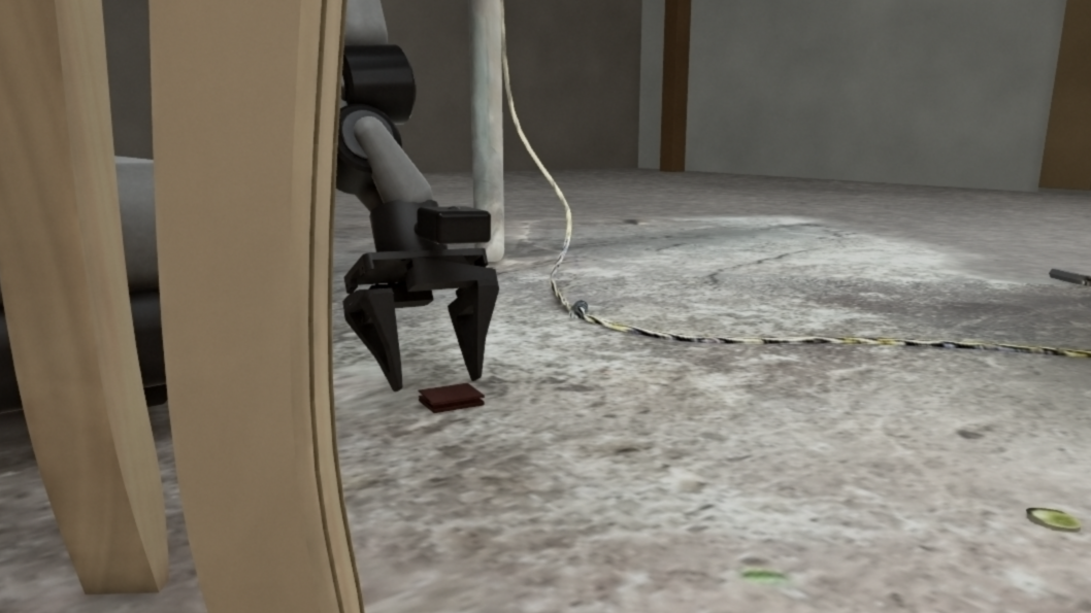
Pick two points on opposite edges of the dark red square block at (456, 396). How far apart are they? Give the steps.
True span: about 5.1 cm
Edge pixels: (419, 402), (481, 393)
Span in the image = sqrt((481 - 419)^2 + (402 - 393)^2) = 63 px
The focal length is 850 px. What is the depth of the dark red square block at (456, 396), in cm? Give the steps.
Depth = focal length * true span / span in the image = 850 * 5.1 / 63 = 68.8 cm
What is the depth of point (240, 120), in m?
0.224
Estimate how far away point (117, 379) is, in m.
0.373
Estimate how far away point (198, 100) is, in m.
0.223
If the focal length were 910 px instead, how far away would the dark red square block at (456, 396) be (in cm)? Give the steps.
Depth = focal length * true span / span in the image = 910 * 5.1 / 63 = 73.7 cm
